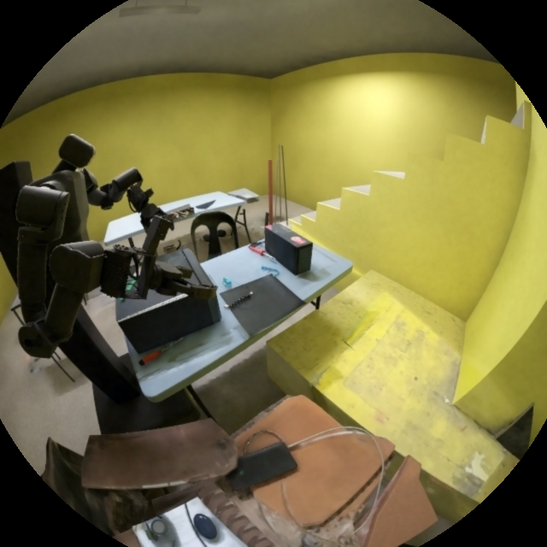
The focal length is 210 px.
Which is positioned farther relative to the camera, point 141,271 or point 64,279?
point 141,271

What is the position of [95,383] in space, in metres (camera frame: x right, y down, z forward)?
(-0.829, 0.511, 0.652)

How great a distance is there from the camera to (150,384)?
535 mm

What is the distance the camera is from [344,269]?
1070 millimetres

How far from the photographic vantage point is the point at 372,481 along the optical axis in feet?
1.006

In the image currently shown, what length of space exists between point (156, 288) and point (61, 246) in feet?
0.712

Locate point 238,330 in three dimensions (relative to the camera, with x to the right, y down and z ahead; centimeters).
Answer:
(-12.8, 20.5, 74.5)

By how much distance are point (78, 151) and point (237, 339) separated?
2.595 ft

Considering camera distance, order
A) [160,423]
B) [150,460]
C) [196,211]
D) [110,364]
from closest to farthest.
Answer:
[150,460]
[110,364]
[160,423]
[196,211]

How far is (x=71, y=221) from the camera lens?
1.272ft

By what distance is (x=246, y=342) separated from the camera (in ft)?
2.331

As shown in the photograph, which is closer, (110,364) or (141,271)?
(141,271)

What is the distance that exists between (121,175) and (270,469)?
1134 millimetres

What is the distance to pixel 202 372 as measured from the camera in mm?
614

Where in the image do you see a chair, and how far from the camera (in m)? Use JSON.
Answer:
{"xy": [217, 216], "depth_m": 1.399}

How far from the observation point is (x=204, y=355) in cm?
64.7

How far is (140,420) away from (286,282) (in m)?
1.036

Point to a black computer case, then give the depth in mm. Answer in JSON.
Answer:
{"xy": [145, 332], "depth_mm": 605}

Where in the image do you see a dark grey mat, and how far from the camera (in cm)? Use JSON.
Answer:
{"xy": [280, 301], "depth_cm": 87.2}

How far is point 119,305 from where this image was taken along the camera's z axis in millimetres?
586
